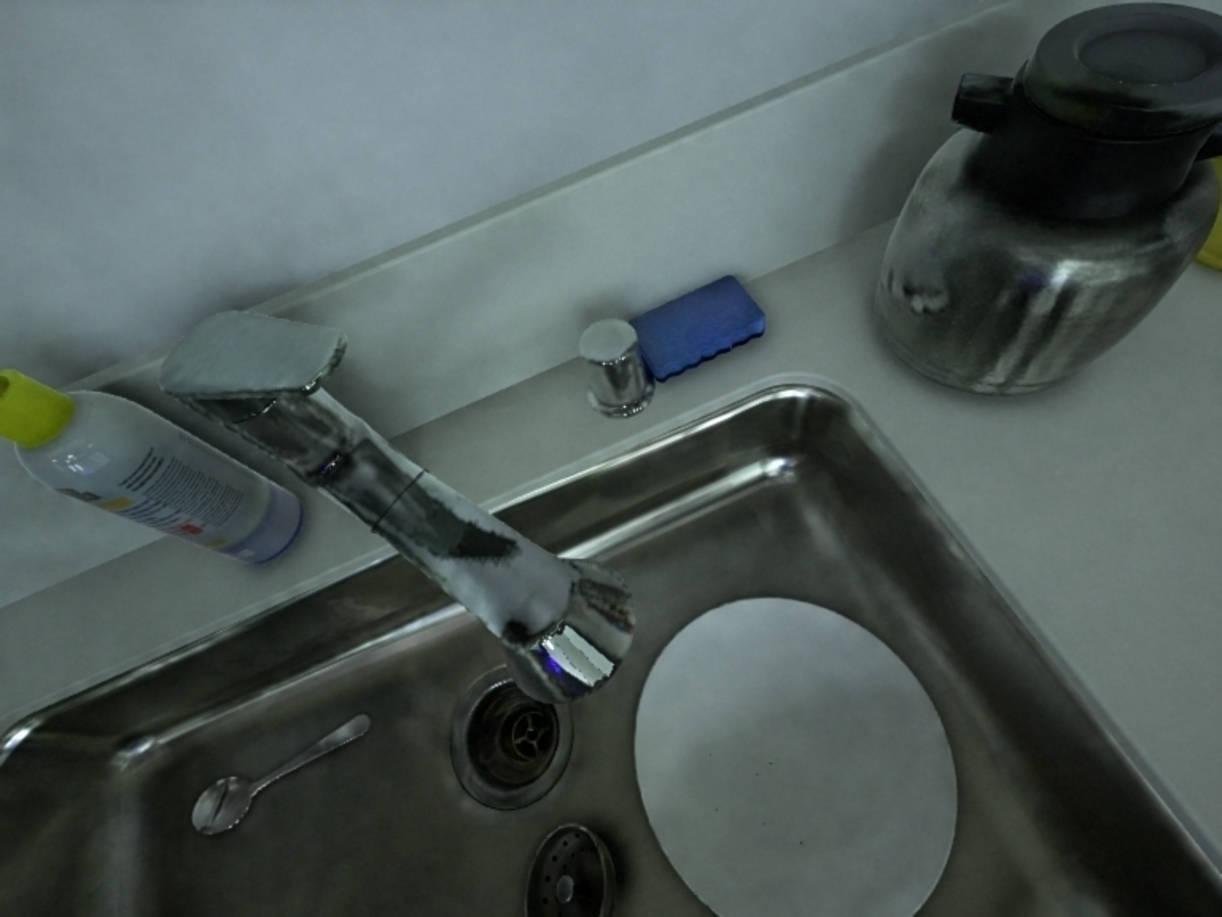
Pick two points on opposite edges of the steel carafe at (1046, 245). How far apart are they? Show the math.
Actual size ≈ 16.5 cm
Opposite edges: (1001, 396), (1082, 130)
Size in the image = sqrt((1082 - 1001)^2 + (396 - 130)^2) = 278 px
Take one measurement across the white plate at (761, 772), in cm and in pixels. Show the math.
Actual size ≈ 23.2 cm
Opposite edges: (634, 757), (951, 757)
Size in the image = 951 - 634 = 317 px
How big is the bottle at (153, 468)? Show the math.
Actual size ≈ 16.3 cm
Opposite edges: (59, 433), (302, 525)
Size in the image = sqrt((302 - 59)^2 + (525 - 433)^2) = 260 px
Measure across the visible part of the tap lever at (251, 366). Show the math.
Actual size ≈ 5.7 cm
Opposite edges: (242, 418), (261, 315)
Size in the image = sqrt((261 - 242)^2 + (418 - 315)^2) = 105 px
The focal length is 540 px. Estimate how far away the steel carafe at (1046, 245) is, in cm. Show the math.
Distance = focal length * actual size / size in the image = 540 * 16.5 / 278 = 32.1 cm
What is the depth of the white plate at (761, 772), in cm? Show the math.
Distance = focal length * actual size / size in the image = 540 * 23.2 / 317 = 39.5 cm
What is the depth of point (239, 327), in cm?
28.2
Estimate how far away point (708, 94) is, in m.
0.341
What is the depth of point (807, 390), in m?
0.437
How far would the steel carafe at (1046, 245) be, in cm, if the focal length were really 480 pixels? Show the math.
Distance = focal length * actual size / size in the image = 480 * 16.5 / 278 = 28.5 cm
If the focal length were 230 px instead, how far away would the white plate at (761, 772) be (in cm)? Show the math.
Distance = focal length * actual size / size in the image = 230 * 23.2 / 317 = 16.8 cm
